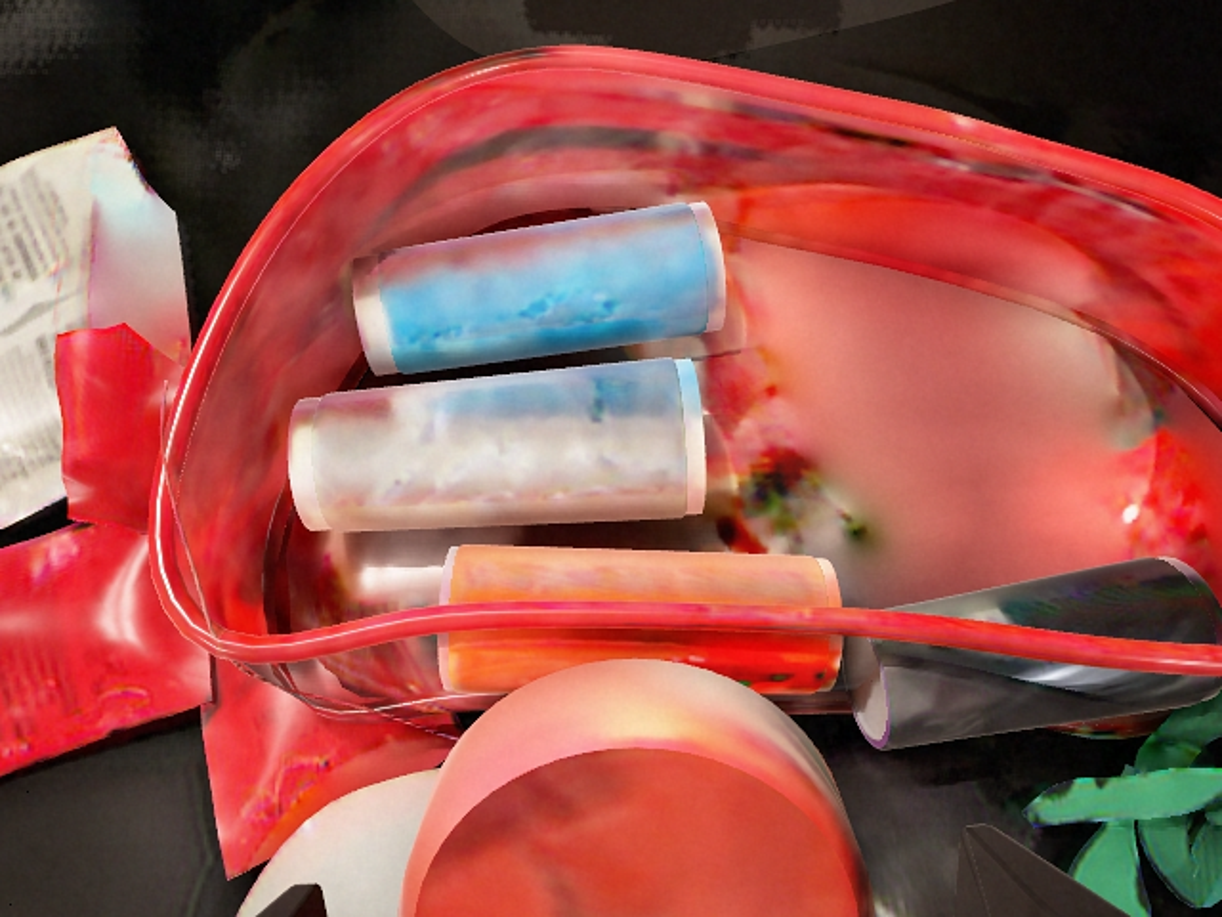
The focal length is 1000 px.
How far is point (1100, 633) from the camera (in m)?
0.13
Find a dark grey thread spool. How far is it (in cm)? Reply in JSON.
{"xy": [915, 696], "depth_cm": 12.5}
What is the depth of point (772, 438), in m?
0.16
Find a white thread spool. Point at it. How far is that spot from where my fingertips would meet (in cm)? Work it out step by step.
Where the fingertips would meet: at (641, 901), depth: about 10.7 cm
White thread spool: at (487, 440), depth: about 13.3 cm
Forward = object depth - fingertip depth = 13.3 - 10.7 = 2.6 cm
Right of the fingertips: about -2.0 cm
Down from the fingertips: about -5.0 cm
Straight-line distance = sqrt(forward^2 + right^2 + down^2) = sqrt(2.6^2 + (-2.0)^2 + (-5.0)^2) = 6.0 cm
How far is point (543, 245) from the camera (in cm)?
15.0
